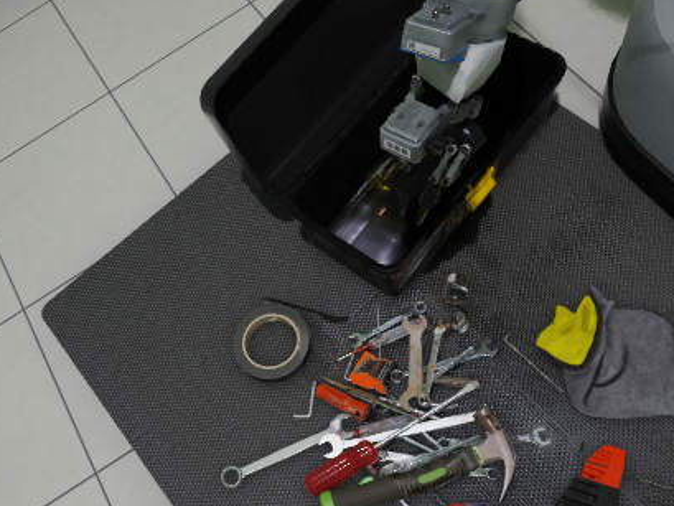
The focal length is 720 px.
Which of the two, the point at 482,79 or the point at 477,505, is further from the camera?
the point at 477,505

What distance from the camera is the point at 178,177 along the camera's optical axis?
1162 millimetres

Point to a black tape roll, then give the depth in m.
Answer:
[277, 310], 1.008 m

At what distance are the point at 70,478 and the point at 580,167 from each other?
0.835 m

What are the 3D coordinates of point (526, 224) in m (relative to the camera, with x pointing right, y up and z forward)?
(0.257, 0.038, 1.037)

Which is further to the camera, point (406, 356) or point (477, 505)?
point (406, 356)

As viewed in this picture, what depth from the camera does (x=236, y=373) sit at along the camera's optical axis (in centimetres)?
99.7

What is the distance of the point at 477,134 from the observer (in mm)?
707

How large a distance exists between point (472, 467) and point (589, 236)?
0.355 meters

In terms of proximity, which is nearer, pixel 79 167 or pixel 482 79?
pixel 482 79

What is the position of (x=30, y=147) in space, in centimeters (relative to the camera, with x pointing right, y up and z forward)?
(-54.4, 18.8, 123.8)

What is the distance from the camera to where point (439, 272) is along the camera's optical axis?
1.023 meters

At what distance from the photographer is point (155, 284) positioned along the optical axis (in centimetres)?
107.7

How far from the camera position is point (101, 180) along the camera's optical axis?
46.57 inches

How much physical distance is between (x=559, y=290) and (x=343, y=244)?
29.5cm

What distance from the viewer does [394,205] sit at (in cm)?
107.5

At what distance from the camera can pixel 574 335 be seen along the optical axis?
3.066ft

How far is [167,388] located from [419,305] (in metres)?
0.370
